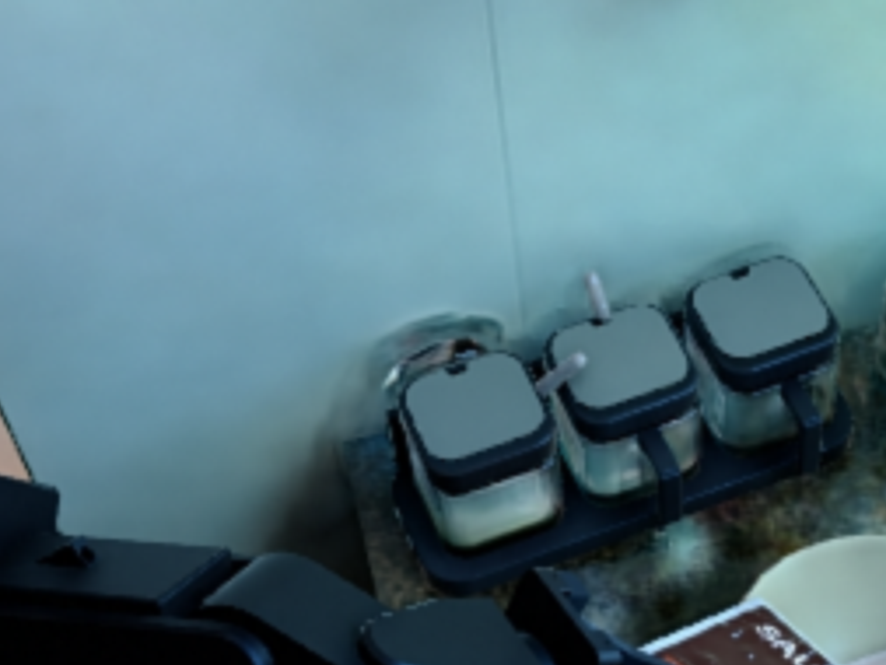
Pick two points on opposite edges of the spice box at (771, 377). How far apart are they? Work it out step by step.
Actual span ≈ 10.8 cm
Edge pixels: (748, 266), (785, 443)
Span in pixels = √((785 − 748)² + (443 − 266)²) = 181 px
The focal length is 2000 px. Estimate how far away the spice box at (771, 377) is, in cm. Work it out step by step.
Distance from the camera = focal length × actual span ÷ span in pixels = 2000 × 10.8 ÷ 181 = 119.3 cm
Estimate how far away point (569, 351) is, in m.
1.14
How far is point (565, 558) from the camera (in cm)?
117.5
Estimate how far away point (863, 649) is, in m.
1.13
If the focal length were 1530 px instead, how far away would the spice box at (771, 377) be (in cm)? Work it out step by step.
Distance from the camera = focal length × actual span ÷ span in pixels = 1530 × 10.8 ÷ 181 = 91.3 cm
